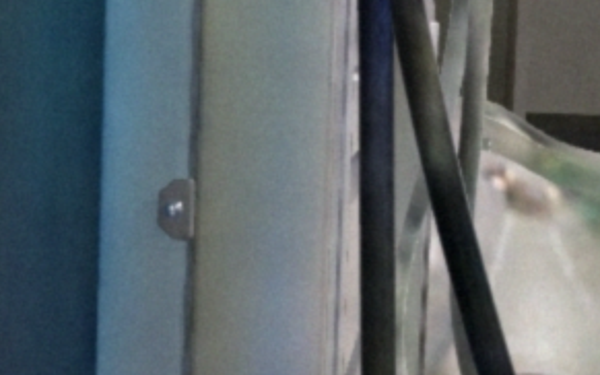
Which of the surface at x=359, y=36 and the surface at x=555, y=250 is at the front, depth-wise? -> the surface at x=359, y=36
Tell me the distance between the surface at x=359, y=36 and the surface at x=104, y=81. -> about 0.040 metres
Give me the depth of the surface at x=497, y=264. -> about 0.385 metres
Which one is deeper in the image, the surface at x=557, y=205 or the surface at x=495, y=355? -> the surface at x=557, y=205
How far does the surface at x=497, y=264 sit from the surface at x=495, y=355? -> about 0.189 metres
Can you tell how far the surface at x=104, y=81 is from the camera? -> about 0.195 metres
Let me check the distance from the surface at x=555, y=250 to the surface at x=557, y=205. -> about 0.018 metres
